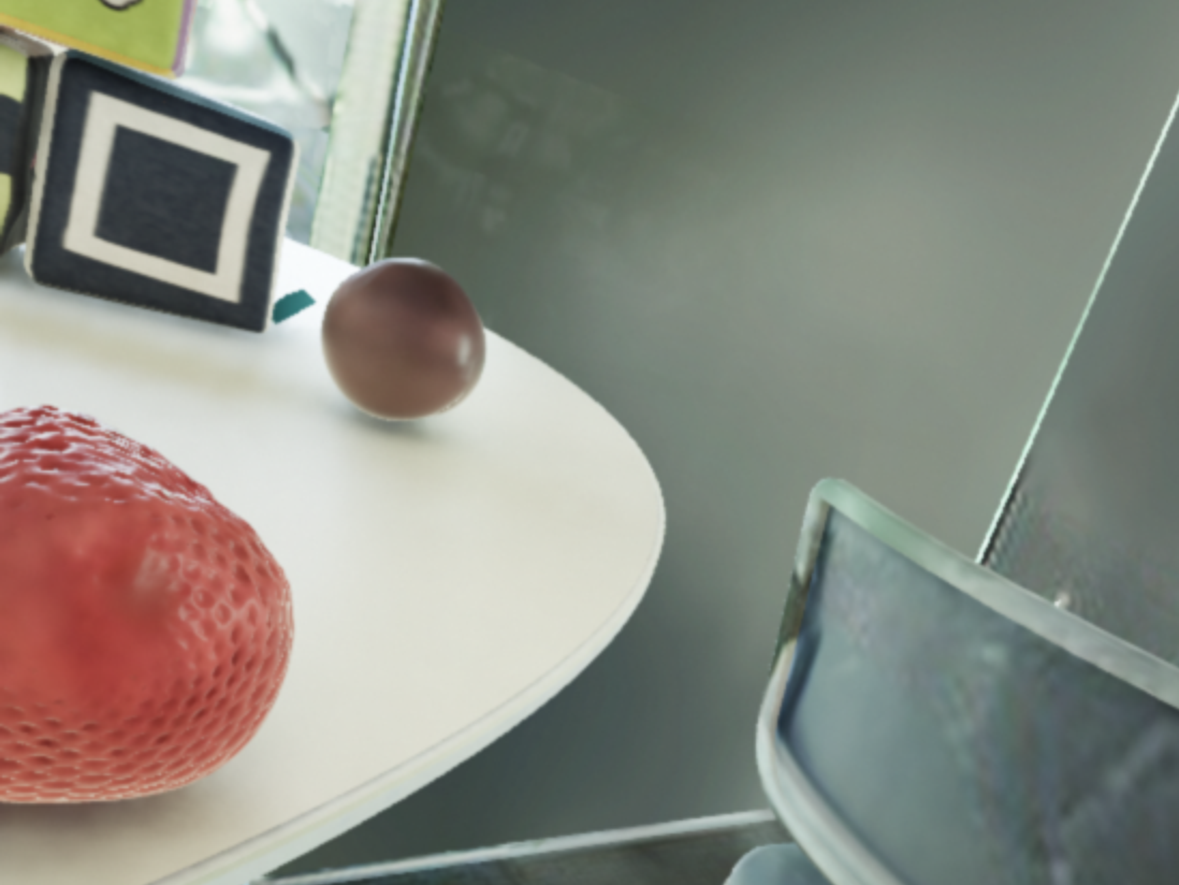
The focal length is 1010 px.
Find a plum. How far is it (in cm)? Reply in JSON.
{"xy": [411, 353], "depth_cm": 32.1}
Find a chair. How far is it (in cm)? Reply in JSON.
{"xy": [1019, 868], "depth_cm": 67.7}
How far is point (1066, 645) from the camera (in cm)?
61.4
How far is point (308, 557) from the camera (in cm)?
22.1
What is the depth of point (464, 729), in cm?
17.6
